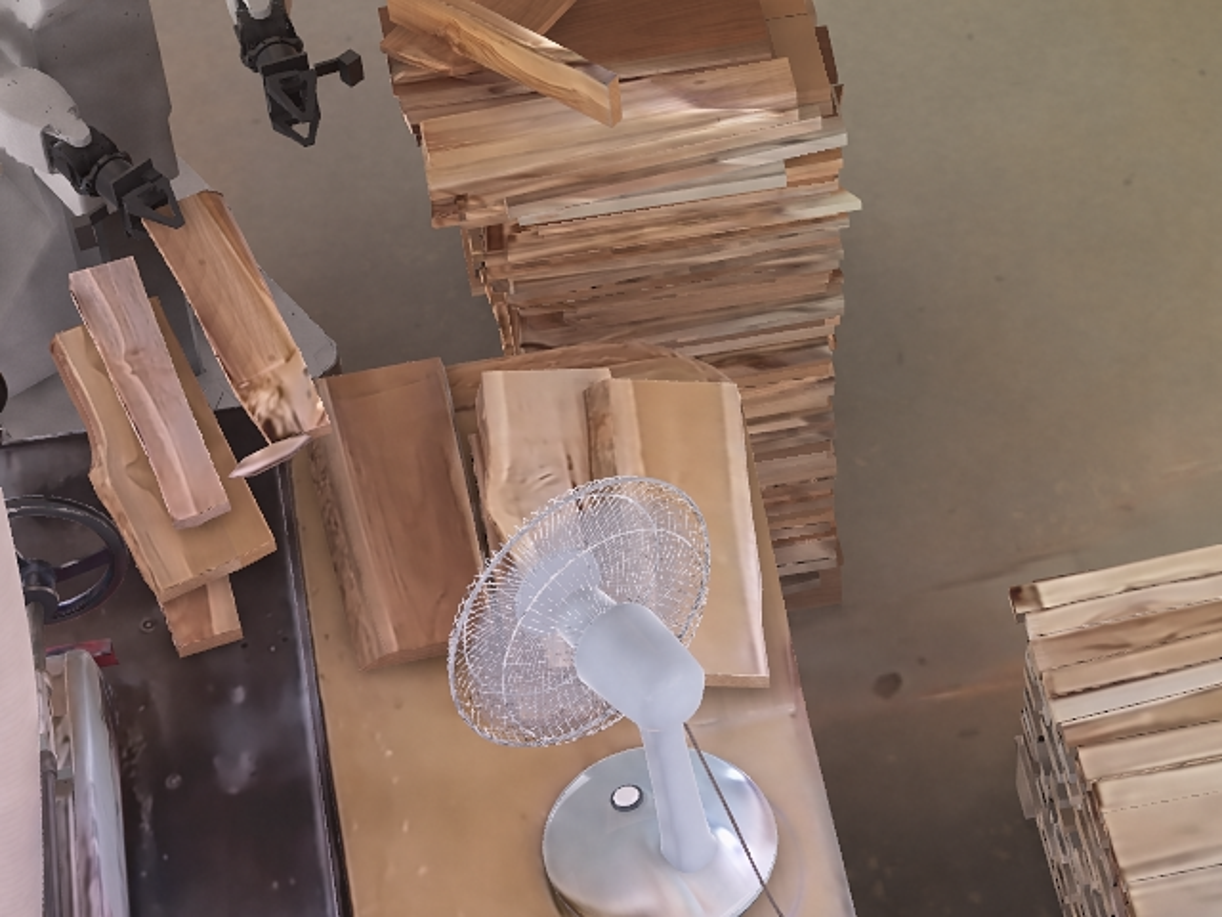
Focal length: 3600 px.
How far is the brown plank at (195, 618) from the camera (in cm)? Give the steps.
True size ≈ 8.5 cm
Edge pixels: (168, 627), (234, 606)
Size in the image = √((234 - 168)² + (627 - 606)²) = 69 px
Distance = focal length × true size / size in the image = 3600 × 8.5 / 69 = 443.5 cm
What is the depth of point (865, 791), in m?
5.322
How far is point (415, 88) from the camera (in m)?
4.571
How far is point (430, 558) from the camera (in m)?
4.481
